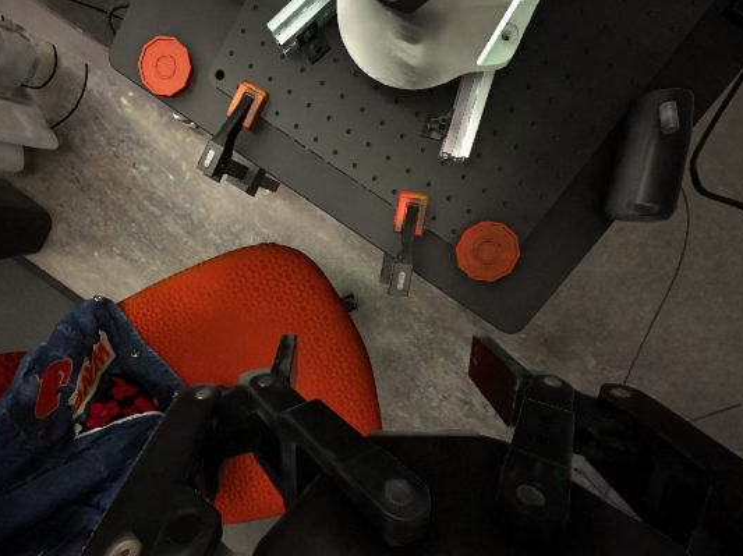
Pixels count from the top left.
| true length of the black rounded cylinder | 0.114 meters |
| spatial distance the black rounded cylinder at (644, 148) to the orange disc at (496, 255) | 0.149 meters |
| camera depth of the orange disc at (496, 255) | 0.352 meters |
